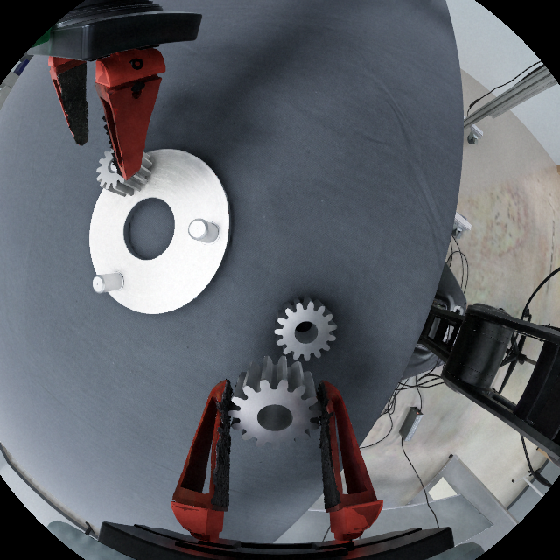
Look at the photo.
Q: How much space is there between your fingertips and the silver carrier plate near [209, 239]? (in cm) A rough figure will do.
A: roughly 10 centimetres
